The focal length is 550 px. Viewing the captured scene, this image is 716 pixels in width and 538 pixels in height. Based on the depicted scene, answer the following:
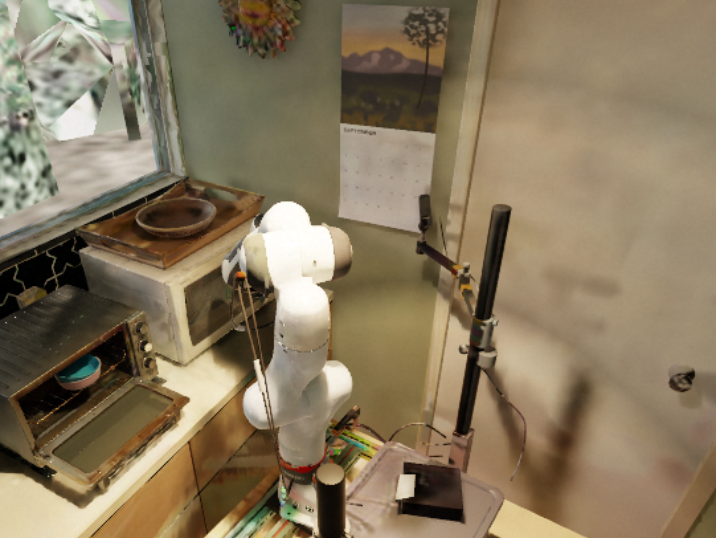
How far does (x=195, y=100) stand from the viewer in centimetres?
197.6

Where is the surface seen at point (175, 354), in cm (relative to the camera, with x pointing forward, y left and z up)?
(159.9, 56.1, -26.4)

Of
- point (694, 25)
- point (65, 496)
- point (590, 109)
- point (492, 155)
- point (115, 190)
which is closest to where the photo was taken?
point (65, 496)

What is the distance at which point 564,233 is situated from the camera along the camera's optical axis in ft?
5.333

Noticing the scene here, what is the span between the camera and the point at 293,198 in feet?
6.450

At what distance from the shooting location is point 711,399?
5.361 ft

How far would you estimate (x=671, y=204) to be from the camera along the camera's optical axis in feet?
4.868

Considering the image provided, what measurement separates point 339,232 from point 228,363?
0.783 meters

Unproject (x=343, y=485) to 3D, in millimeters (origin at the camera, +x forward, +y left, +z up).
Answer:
(657, 21, -272)

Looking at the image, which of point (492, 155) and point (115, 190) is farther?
point (115, 190)

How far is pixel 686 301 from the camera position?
1.559 meters

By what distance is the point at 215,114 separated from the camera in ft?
6.446

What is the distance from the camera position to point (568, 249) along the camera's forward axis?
1.638 metres

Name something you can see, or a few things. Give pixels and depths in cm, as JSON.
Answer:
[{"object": "toaster oven", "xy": [105, 423], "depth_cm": 130.8}]

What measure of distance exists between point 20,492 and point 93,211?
974mm

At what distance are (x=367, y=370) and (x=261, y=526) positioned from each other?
0.933 metres

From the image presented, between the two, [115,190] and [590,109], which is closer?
[590,109]

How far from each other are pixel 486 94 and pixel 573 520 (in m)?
1.536
